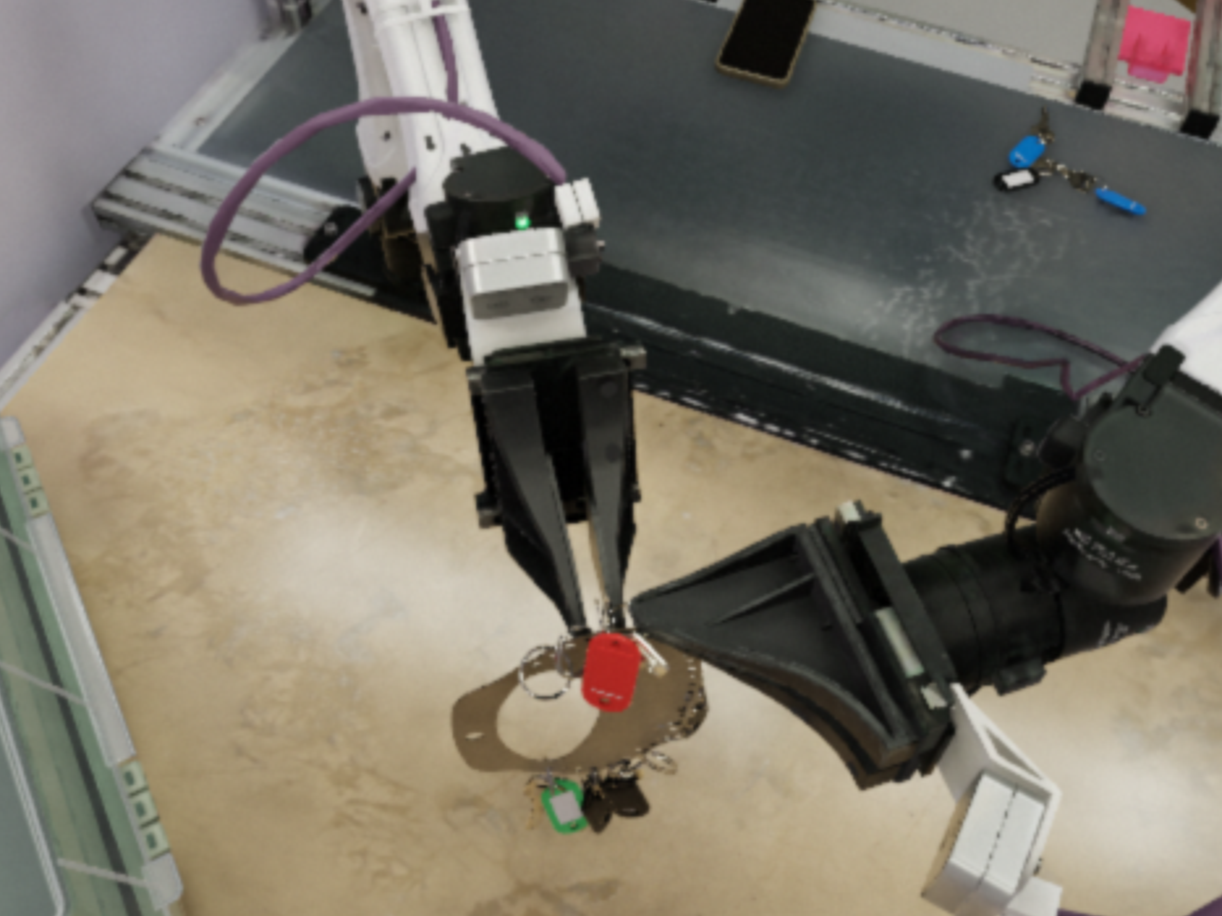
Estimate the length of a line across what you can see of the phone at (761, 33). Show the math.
Actual size ~ 7.6 cm
Opposite edges: (733, 23), (800, 48)
Apparent size = sqrt((800 - 733)**2 + (48 - 23)**2) = 72 px
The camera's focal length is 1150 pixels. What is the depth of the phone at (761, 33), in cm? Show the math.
Depth = focal length * actual size / apparent size = 1150 * 7.6 / 72 = 121.4 cm
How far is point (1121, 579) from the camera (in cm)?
42.1
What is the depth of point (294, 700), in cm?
76.9
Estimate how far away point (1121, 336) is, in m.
1.00
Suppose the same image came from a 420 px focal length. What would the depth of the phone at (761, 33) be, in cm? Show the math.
Depth = focal length * actual size / apparent size = 420 * 7.6 / 72 = 44.3 cm
